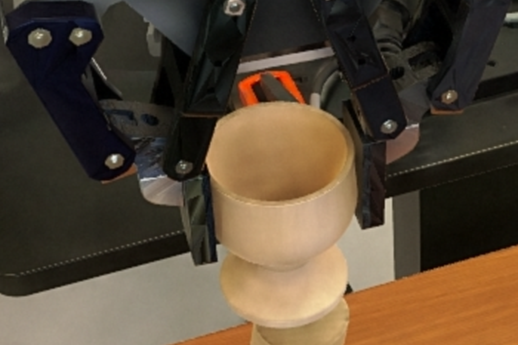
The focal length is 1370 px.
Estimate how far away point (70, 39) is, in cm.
34.1
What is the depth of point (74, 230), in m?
0.672
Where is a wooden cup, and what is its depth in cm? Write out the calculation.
Pixel: (277, 245)
Endpoints: (276, 102), (292, 327)
Span in the image = √((292 - 276)² + (327 - 102)²) = 226 px
Physical span ≈ 7.0 cm
Distance from the camera = focal length × physical span / span in the image = 1370 × 7.0 / 226 = 42.4 cm
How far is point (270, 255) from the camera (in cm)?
40.3
